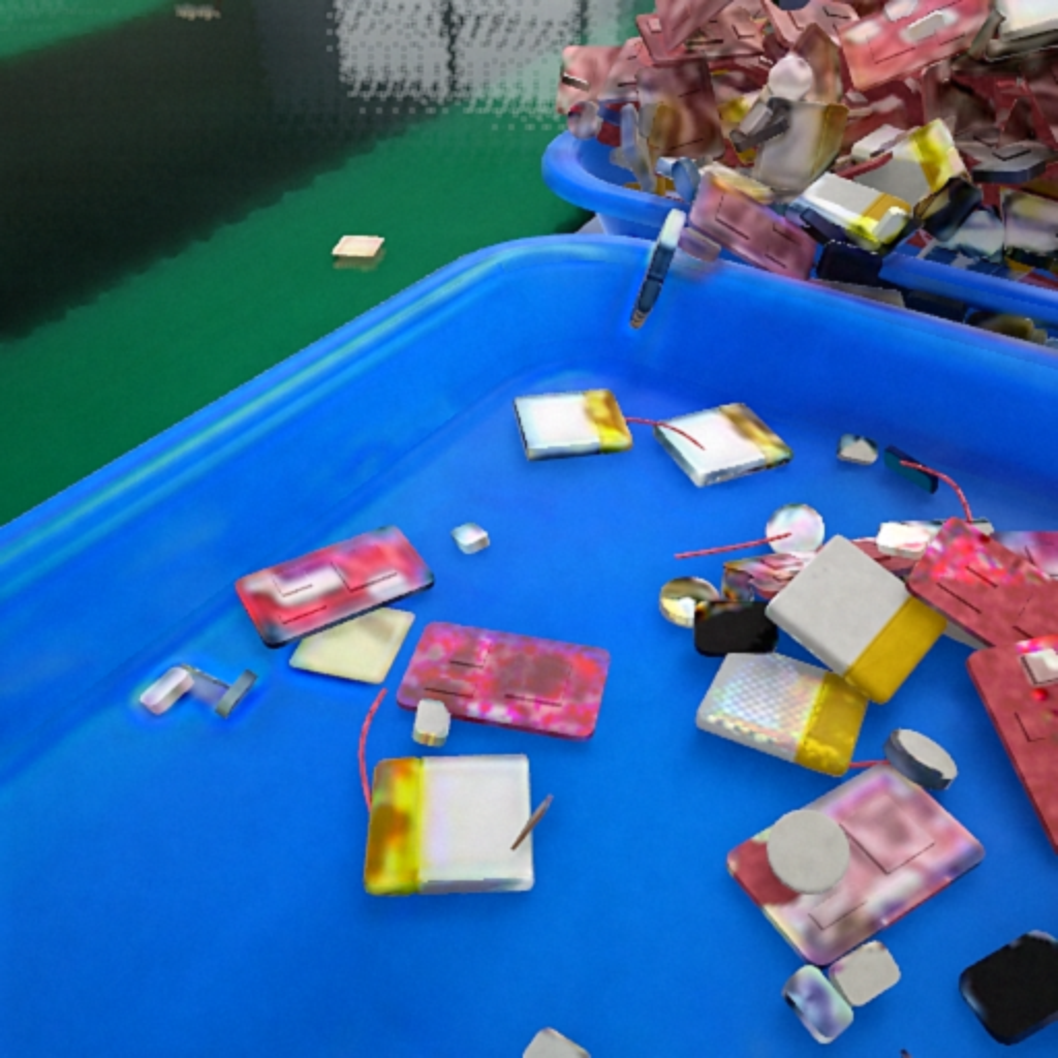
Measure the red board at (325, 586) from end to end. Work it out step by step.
Actual size ≈ 2.8 cm
Endpoints: (250, 617), (416, 551)
Size in the image = √((416 - 250)² + (617 - 551)²) = 179 px
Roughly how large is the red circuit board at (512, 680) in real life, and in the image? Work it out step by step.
Actual size ≈ 2.8 cm
Endpoints: (409, 662), (600, 697)
Size in the image = √((600 - 409)² + (697 - 662)²) = 194 px
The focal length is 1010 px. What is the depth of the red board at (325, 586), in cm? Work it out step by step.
Distance = focal length · actual size / size in the image = 1010 · 2.8 / 179 = 15.8 cm
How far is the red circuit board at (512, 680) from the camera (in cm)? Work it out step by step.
Distance = focal length · actual size / size in the image = 1010 · 2.8 / 194 = 14.6 cm
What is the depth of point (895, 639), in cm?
14.1
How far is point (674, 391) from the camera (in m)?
0.207
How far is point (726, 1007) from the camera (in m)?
0.111
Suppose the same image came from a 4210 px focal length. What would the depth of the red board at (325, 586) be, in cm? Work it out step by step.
Distance = focal length · actual size / size in the image = 4210 · 2.8 / 179 = 65.9 cm
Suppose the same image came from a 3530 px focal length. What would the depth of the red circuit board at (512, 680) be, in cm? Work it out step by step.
Distance = focal length · actual size / size in the image = 3530 · 2.8 / 194 = 50.9 cm
